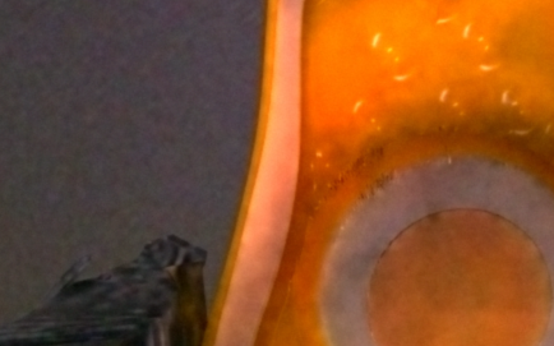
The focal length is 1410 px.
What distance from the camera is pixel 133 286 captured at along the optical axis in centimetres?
12.7

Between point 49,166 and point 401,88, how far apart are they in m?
0.14

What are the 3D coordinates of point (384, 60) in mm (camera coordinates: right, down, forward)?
(10, -11, 133)

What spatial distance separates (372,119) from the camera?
0.13m

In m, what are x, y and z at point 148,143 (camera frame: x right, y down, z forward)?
(-0.023, -0.005, 0.260)

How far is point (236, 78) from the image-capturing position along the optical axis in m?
0.26

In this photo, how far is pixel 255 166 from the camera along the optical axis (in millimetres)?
131

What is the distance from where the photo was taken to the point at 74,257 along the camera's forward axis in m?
0.27

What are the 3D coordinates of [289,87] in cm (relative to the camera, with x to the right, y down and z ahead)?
(0.1, -0.8, 12.8)

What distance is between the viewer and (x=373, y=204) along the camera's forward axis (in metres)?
0.13

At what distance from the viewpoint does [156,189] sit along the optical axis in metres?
0.26

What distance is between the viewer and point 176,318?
0.13 m

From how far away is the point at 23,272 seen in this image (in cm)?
27.1
